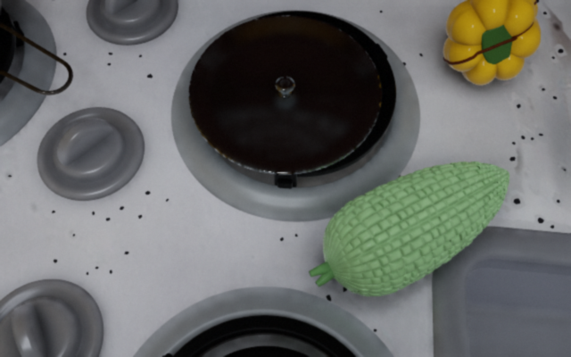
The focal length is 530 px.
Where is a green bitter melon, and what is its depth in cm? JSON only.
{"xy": [386, 261], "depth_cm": 20.4}
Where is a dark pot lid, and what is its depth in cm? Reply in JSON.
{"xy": [266, 119], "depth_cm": 25.3}
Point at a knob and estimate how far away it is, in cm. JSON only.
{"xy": [110, 152], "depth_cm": 26.0}
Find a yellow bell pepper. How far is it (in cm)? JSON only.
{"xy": [485, 32], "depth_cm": 25.8}
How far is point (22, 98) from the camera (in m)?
0.276
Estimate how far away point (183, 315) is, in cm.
22.7
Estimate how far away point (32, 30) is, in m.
0.295
